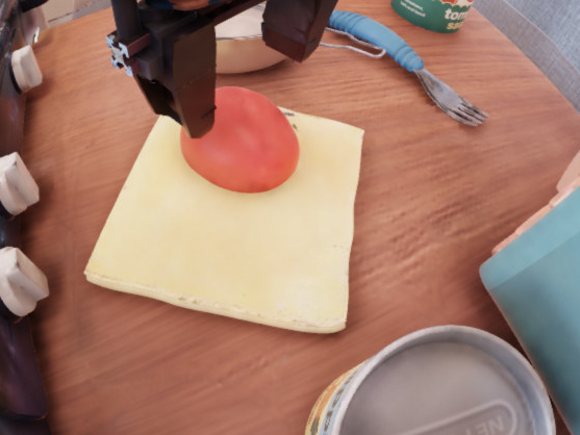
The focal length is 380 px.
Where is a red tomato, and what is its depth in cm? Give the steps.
Position in the image: (225, 158)
Edge pixels: (208, 181), (276, 106)
Size in pixels = sqrt((276 - 208)^2 + (181 - 106)^2) = 101 px
True size: about 4.2 cm
Distance = focal length * true size / size in pixels = 380 * 4.2 / 101 = 15.8 cm
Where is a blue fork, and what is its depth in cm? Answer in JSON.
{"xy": [367, 26], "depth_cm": 21.8}
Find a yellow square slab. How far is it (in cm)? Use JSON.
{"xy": [184, 225], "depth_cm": 14.6}
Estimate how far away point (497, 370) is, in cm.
10.0
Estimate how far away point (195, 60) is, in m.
0.086
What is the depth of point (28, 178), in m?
0.123
